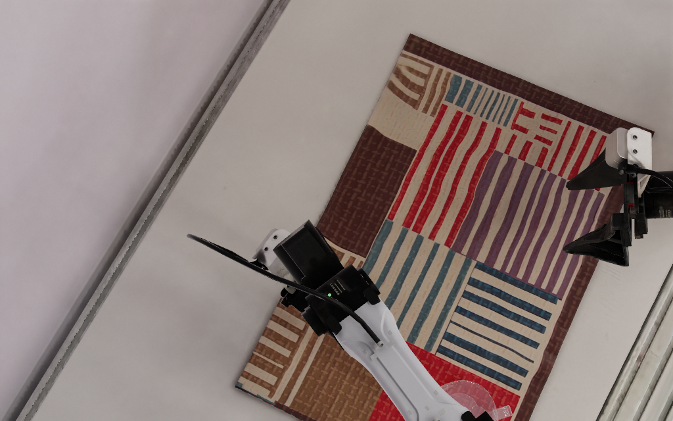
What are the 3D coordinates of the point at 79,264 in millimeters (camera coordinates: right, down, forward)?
(-377, 80, 1415)

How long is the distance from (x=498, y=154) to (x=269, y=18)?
438 millimetres

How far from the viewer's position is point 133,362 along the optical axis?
4.607 ft

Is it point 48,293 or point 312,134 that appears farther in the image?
point 312,134

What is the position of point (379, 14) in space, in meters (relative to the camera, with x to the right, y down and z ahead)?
(0.068, -0.307, 1.516)

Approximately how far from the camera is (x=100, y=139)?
1.288m

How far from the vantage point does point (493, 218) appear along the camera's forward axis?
4.629 feet

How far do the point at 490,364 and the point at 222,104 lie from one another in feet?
1.906

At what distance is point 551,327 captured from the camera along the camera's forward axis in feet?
4.466

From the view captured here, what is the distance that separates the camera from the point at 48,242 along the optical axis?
1.295m

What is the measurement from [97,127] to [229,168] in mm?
257

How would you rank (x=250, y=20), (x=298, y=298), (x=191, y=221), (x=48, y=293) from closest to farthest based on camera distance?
(x=298, y=298) → (x=48, y=293) → (x=191, y=221) → (x=250, y=20)

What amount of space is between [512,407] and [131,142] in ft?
2.145

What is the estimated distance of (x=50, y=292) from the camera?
54.00 inches

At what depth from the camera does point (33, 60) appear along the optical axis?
1059mm

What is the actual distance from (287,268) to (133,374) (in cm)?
38.3

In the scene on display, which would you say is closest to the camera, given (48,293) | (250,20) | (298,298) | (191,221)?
(298,298)

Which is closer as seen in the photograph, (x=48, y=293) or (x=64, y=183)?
(x=64, y=183)

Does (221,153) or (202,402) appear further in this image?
(221,153)

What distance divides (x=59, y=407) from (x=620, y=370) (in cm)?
80.1

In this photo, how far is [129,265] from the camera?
1444mm

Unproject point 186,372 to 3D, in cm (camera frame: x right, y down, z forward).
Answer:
(-21.7, 23.4, 139.4)

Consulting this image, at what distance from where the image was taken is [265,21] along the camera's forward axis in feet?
5.132
